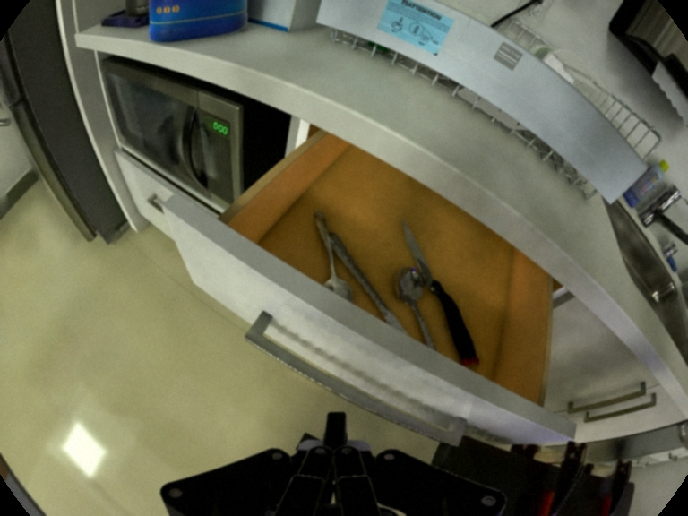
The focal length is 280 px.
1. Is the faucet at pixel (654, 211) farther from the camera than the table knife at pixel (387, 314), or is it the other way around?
faucet
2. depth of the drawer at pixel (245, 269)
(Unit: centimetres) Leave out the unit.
19.5
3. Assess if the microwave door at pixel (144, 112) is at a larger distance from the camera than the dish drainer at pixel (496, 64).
Yes.
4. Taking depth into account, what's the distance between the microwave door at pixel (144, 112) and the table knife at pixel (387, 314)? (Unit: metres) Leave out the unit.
0.679
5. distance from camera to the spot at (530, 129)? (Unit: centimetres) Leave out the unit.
31.1
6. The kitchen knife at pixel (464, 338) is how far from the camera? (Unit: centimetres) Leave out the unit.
33.3
